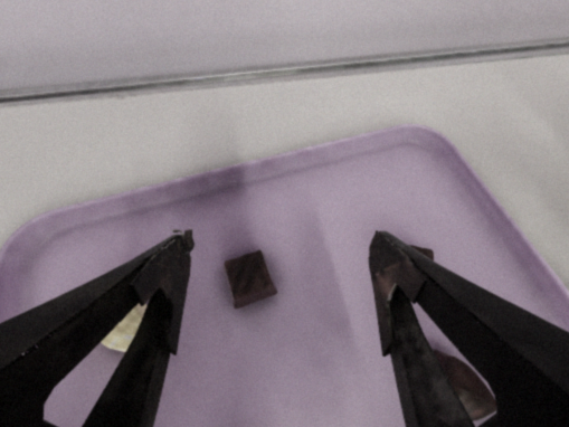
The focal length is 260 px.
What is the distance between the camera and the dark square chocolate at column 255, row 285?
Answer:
14.2 centimetres
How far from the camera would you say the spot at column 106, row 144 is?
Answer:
20.2 centimetres
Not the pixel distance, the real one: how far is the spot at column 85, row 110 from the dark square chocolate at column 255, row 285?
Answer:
20.7 centimetres
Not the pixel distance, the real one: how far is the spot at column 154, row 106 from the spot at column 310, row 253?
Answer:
17.9 centimetres
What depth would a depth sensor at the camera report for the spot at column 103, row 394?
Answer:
7.4 centimetres
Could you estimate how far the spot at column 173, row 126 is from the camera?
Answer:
21.3 centimetres
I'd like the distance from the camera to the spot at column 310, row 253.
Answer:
16.9 centimetres
